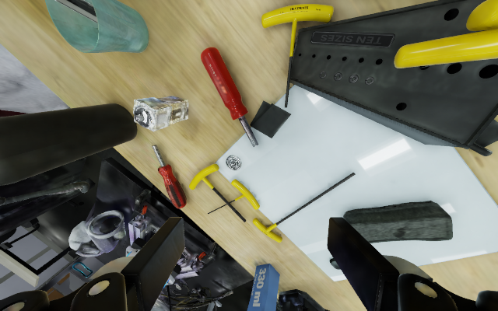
End to end, the small rectangular block at pixel (173,106) spans about 8.8 cm.
The small rectangular block at pixel (173,106) lies at a distance from the yellow wrench at pixel (481,40) of about 28.8 cm.
Looking through the camera, the black bottle at pixel (57,131) is about 22.2 cm away.
To fit around the small rectangular block at pixel (173,106), the fingers should spread 4.9 cm.
The dark grey eraser at pixel (389,218) and the black bottle at pixel (57,131) are 50.9 cm apart.
